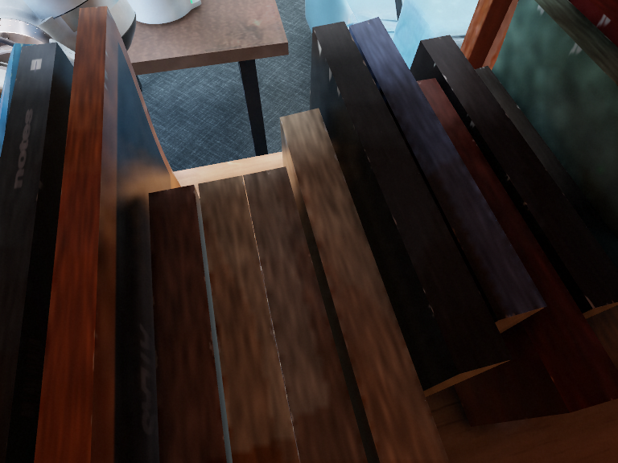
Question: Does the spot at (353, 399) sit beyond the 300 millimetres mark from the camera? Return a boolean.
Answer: False

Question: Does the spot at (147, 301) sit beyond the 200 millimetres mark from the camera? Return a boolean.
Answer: False

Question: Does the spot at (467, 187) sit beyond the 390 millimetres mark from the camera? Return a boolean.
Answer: False

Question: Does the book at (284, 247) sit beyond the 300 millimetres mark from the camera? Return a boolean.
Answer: False

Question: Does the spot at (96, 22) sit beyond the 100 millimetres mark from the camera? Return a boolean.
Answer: True

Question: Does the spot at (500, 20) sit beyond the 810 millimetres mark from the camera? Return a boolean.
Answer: False

